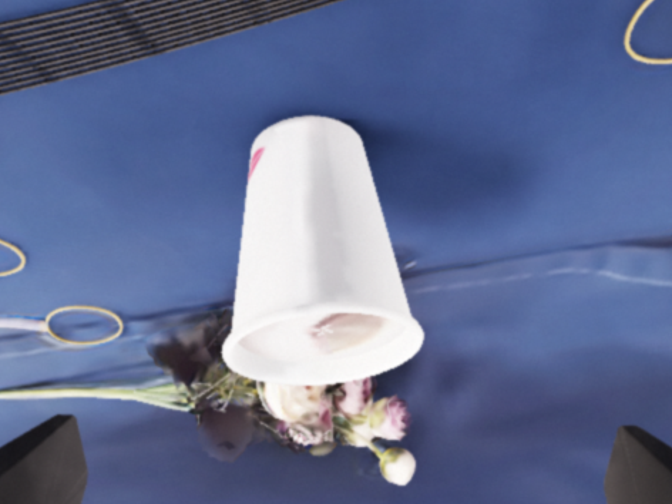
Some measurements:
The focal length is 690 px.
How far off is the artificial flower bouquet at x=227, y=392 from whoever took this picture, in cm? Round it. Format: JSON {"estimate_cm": 38}
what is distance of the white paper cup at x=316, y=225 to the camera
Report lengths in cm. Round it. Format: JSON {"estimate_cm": 24}
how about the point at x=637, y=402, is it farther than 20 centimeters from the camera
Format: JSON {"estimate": true}
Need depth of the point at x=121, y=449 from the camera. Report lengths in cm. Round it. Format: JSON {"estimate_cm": 53}
